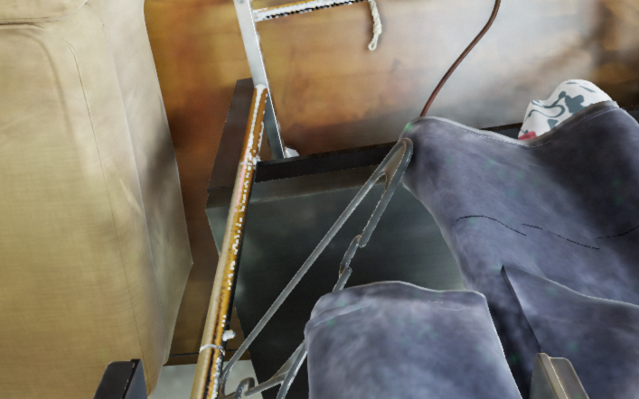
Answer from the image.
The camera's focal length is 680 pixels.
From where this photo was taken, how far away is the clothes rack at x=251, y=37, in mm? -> 1130 mm
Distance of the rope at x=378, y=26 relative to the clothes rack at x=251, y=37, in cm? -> 23.8 cm
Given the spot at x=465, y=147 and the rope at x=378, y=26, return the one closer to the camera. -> the spot at x=465, y=147
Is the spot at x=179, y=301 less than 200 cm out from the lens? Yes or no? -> yes
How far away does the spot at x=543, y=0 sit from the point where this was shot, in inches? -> 47.5 in
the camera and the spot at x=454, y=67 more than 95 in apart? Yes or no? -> no
